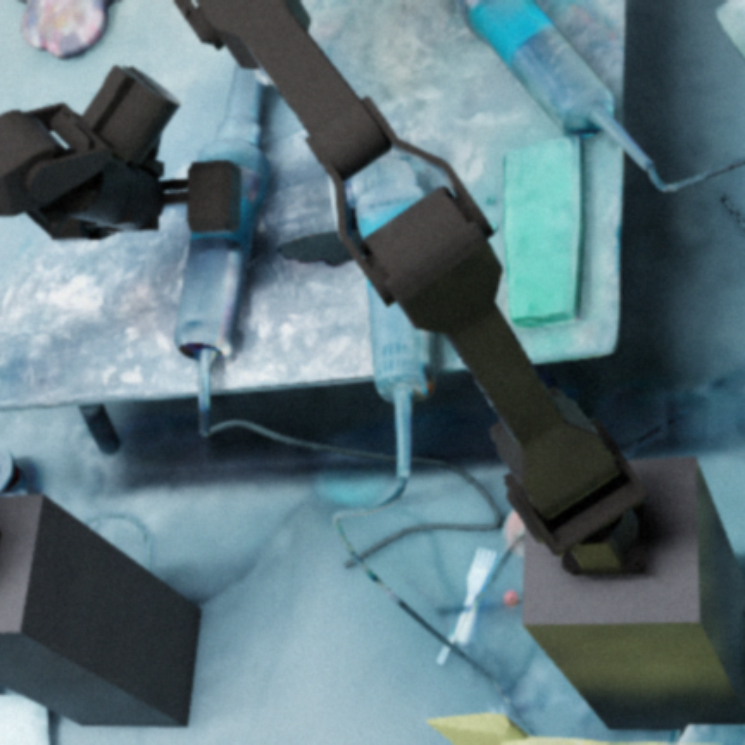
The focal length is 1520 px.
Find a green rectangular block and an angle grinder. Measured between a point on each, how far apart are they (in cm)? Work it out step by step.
Green rectangular block: at (532, 228), depth ≈ 136.0 cm
Angle grinder: at (509, 35), depth ≈ 142.5 cm
Gap across the image ≈ 18.7 cm
Depth gap = 142.5 - 136.0 = 6.5 cm
Straight-line distance = √(gap across the image² + depth gap²) = √(18.7² + 6.5²) = 19.8 cm
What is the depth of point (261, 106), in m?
1.555
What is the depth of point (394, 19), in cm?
157.6
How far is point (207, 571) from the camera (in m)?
1.823
